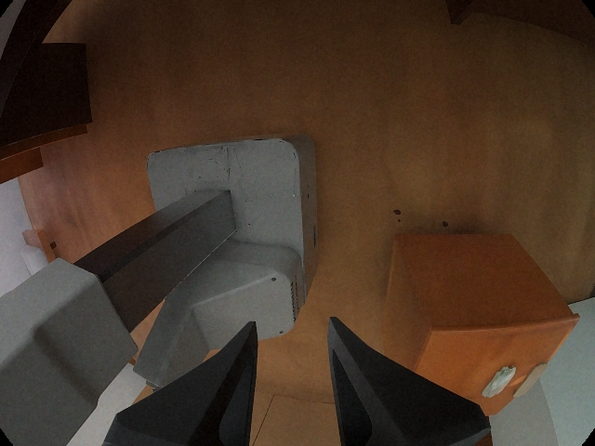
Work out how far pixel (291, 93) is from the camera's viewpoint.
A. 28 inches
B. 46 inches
A

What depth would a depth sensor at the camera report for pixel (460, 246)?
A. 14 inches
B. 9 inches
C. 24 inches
C

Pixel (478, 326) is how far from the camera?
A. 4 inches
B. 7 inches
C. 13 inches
C

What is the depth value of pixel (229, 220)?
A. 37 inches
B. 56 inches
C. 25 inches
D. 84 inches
C

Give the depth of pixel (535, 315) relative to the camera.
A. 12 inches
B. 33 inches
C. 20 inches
A

